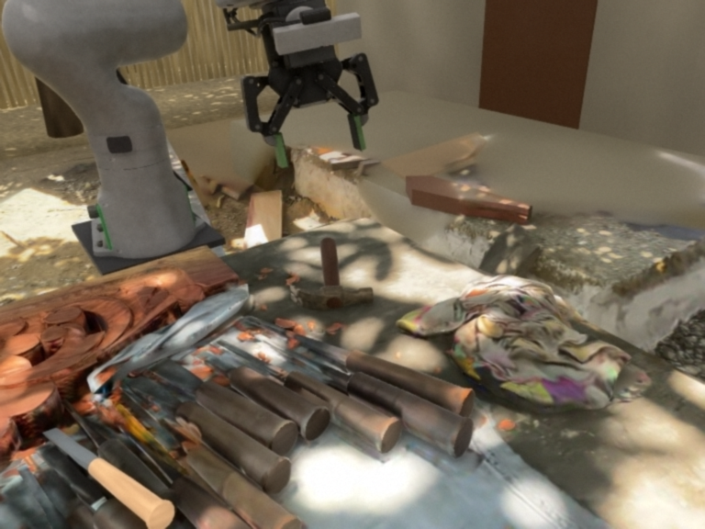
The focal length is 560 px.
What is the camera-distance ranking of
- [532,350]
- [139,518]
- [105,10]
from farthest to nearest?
[105,10], [532,350], [139,518]

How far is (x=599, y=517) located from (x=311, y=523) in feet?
0.774

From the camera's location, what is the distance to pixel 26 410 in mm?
558

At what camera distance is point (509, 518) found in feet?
1.516

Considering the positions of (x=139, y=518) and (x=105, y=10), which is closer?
(x=139, y=518)

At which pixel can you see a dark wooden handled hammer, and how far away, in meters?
(345, 297), 0.749 meters

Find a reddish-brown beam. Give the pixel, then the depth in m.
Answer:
[515,215], 2.304 m

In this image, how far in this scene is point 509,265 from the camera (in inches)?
83.57

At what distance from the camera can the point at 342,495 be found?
0.488 m

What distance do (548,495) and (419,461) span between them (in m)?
0.113

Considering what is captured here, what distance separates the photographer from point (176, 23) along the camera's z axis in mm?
834

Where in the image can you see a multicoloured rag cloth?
(516, 363)

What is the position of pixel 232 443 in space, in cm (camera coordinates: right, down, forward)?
(-10.8, 16.0, 50.6)

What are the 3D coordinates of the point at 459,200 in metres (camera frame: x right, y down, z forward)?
(0.459, -0.274, 2.414)

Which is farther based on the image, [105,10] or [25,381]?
[105,10]

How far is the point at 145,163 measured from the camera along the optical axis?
0.851m

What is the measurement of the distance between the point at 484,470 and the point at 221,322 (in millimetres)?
376

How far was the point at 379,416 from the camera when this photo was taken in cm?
53.1

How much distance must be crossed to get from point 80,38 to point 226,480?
0.591m

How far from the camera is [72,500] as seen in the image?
0.495 meters
